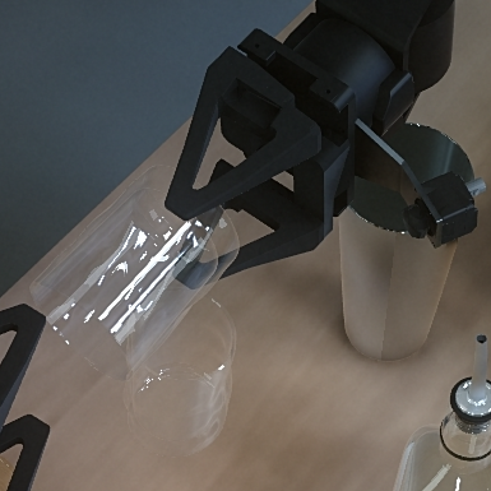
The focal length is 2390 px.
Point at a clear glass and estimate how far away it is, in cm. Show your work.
Pixel: (162, 260)
Endpoints: (89, 223), (185, 314)
Size in pixels = √((185 - 89)² + (314 - 223)²) = 132 px
True size ≈ 6.5 cm
Depth = focal length · true size / size in pixels = 2390 · 6.5 / 132 = 117.7 cm
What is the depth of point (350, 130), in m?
1.198
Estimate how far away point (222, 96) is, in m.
1.172
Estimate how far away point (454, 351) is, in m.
1.552
